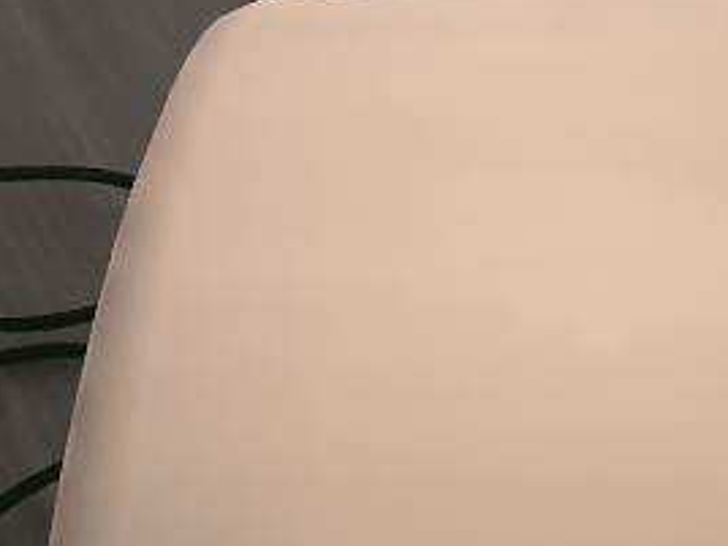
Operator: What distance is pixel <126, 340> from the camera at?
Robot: 82 mm
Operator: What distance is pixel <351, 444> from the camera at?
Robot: 77 mm
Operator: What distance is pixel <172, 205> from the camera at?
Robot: 88 mm
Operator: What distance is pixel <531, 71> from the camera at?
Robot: 93 mm
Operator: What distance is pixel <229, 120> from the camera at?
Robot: 92 mm
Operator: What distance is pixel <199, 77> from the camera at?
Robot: 98 mm
